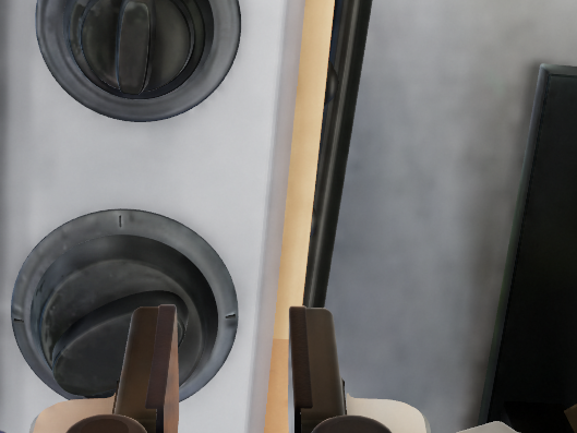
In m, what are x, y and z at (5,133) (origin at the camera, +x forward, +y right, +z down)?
(0.330, -0.072, -0.021)

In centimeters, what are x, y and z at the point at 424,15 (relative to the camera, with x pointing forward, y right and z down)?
(92.4, 9.7, -14.2)

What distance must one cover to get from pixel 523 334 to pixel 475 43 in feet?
0.726

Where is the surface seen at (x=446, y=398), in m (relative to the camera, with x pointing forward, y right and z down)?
(1.046, 0.125, 0.144)

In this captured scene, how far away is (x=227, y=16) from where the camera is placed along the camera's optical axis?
31.9 cm

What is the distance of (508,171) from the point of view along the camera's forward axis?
38.31 inches

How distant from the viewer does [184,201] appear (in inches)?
13.38

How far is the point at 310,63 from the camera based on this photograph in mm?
342

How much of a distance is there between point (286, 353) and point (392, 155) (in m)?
0.600

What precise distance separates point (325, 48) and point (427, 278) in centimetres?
67.6

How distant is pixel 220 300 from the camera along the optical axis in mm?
348

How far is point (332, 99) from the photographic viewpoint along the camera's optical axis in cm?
40.8

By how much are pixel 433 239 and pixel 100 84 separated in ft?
2.281

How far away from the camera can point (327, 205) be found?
16.57 inches

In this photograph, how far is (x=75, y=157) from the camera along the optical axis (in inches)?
13.13

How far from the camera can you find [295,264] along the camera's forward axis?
36.4 centimetres
